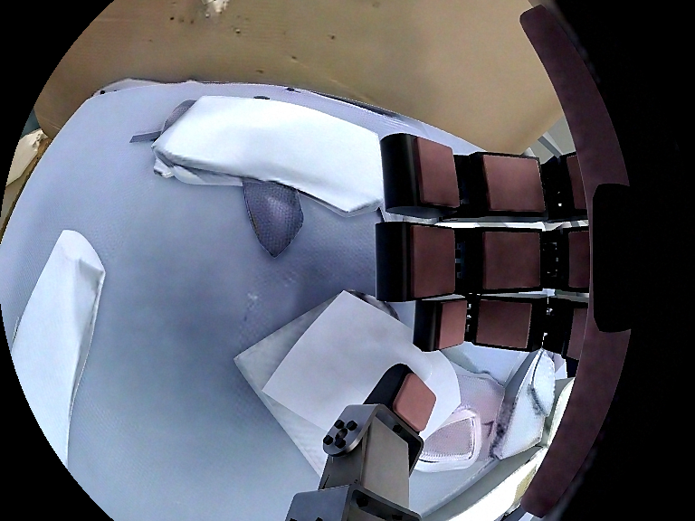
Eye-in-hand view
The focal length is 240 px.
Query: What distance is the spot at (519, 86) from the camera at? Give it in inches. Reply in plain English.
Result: Close to 8.9 in.
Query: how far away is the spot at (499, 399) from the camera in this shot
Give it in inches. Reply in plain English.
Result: 6.5 in from the camera.
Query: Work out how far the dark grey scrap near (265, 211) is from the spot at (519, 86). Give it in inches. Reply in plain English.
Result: It's about 15.5 in.
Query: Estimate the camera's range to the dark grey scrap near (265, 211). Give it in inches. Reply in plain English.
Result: Its depth is about 6.4 in.
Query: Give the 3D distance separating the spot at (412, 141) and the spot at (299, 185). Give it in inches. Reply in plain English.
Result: About 4.8 in.
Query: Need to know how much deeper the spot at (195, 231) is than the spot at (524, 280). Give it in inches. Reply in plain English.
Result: by 2.5 in
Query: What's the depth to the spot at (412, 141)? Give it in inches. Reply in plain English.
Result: Roughly 2.9 in from the viewpoint.
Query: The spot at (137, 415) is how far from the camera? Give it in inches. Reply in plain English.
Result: Somewhere near 3.4 in.
